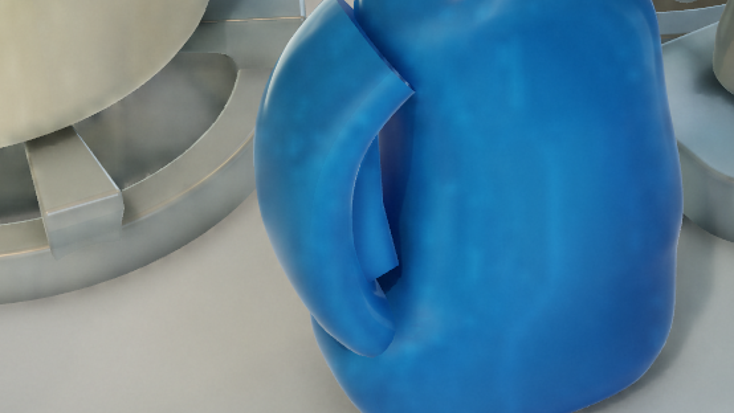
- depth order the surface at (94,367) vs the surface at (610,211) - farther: The surface at (94,367)
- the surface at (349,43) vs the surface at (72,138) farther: The surface at (72,138)
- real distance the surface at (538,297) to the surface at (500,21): 6 cm
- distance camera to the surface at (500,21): 31 cm
